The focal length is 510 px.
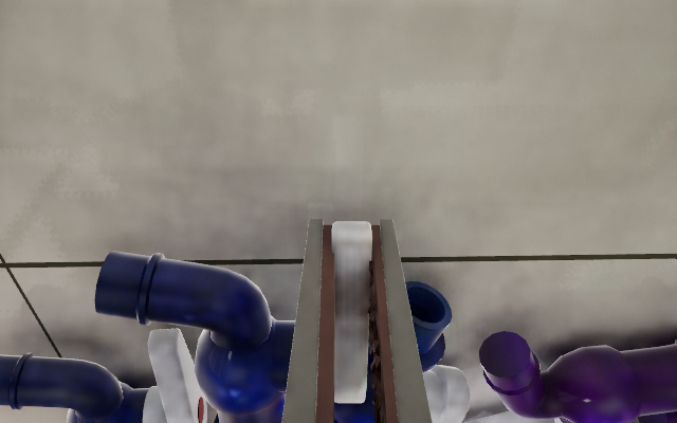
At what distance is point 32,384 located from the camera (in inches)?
6.83

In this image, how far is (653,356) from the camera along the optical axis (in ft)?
0.589

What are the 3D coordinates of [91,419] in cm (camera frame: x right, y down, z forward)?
(-8.8, 7.4, 18.4)

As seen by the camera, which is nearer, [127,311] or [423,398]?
[423,398]

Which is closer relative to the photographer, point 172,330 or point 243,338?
point 243,338

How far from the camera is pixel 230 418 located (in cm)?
15.4

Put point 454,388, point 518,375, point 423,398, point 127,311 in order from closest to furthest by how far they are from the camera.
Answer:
point 423,398
point 127,311
point 518,375
point 454,388

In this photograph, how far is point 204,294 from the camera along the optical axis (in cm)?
12.9

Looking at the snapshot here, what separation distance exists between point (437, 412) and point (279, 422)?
5.8 centimetres

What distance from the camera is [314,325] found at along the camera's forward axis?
4.10 inches

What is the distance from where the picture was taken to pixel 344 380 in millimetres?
142

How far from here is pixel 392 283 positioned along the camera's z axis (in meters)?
0.113

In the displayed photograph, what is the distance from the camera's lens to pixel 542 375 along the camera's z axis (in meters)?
0.188

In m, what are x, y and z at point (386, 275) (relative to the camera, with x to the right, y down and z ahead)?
(0.011, 0.014, 0.115)

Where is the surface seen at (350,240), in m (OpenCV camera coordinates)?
(0.003, 0.007, 0.121)

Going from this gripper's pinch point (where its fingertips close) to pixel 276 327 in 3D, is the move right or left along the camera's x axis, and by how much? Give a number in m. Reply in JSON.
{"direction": "left", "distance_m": 0.021}

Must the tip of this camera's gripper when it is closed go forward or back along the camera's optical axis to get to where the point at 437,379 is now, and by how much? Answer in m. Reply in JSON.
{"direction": "forward", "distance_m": 0.055}

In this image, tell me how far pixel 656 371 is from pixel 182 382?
0.162m

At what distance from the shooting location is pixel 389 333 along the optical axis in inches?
4.06

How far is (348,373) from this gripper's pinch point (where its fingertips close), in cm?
3.4

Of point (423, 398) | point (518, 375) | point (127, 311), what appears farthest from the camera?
point (518, 375)

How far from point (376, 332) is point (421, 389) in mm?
17

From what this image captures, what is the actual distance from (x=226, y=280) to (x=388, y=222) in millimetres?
44

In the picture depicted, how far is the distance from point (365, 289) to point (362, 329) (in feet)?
0.043

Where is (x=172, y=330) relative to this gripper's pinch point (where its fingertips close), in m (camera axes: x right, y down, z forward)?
(-0.059, 0.029, 0.037)

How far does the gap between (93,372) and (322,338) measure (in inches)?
4.69
